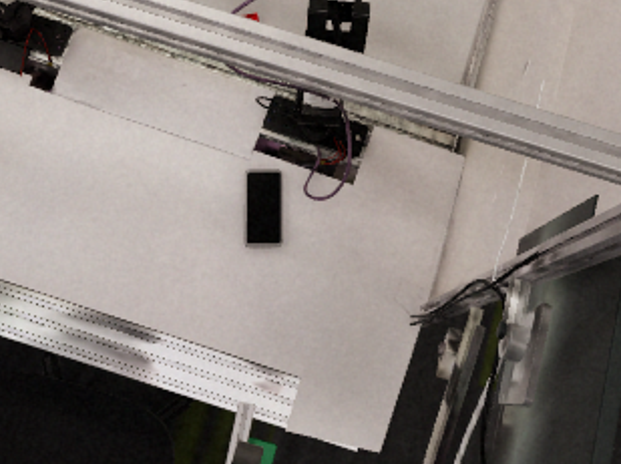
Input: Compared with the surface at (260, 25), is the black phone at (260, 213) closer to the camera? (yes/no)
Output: no
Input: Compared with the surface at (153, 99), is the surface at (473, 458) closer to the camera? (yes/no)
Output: no
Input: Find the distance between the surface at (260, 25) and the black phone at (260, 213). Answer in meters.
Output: ~0.99 m
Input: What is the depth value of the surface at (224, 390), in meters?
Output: ~1.54 m
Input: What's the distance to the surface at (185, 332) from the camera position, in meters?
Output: ~1.54 m
